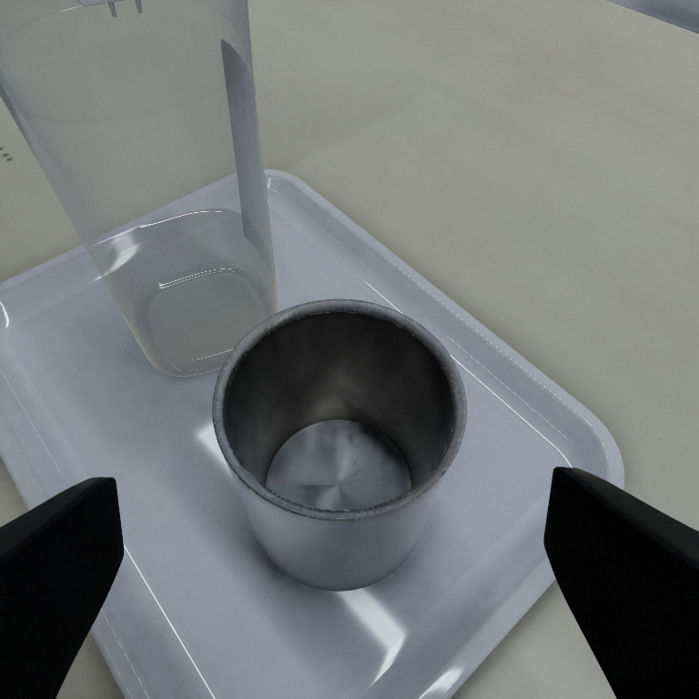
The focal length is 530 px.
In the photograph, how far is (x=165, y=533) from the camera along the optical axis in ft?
0.663

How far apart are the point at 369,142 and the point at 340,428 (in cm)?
22.2

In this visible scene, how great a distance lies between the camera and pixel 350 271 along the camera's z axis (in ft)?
0.930

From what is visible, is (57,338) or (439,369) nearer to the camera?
(439,369)

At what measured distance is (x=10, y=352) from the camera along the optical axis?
24.8 centimetres

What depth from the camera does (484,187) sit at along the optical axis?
13.04 inches

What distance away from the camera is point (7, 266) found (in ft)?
0.931

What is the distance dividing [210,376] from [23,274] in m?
0.113

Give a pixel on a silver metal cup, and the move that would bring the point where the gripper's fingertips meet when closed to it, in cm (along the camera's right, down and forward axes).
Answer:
(352, 449), offset (0.4, 0.2, 8.7)

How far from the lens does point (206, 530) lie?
8.00 inches

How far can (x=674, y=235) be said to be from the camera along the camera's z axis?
310 millimetres

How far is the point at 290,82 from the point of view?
0.399 m

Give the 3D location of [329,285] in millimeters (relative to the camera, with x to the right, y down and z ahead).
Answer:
(-10, -33, 278)

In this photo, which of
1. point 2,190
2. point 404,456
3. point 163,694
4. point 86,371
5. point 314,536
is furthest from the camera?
point 2,190

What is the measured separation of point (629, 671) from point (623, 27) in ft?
1.758

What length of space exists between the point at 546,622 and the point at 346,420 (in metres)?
0.102

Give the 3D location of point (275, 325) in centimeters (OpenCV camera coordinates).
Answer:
(-2.3, -0.7, 16.2)

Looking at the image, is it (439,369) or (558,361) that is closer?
(439,369)
